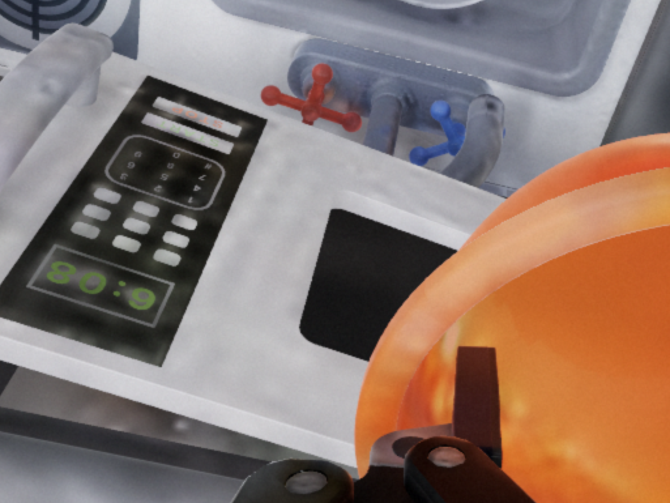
> How far is the blue tap handle at pixel [456, 141] from me, looking through this camera?
A: 32.5cm
B: 52.4cm
B: 52.4cm
> the microwave door at pixel [116, 177] vs the red tap handle at pixel [323, 77], which is further away
A: the microwave door
B: the red tap handle
B: the red tap handle
> Check whether the distance from the camera to the surface at [145, 374] exceeds 52cm.
A: Yes
B: No
B: No
> What depth would a depth sensor at the camera report for the surface at [470, 260]?
A: 6.1cm
B: 3.1cm
C: 1.5cm
D: 12.0cm
D: 12.0cm
> For this image, is the surface at [71, 292] less than 20cm away from the camera?
A: Yes
B: No
B: No
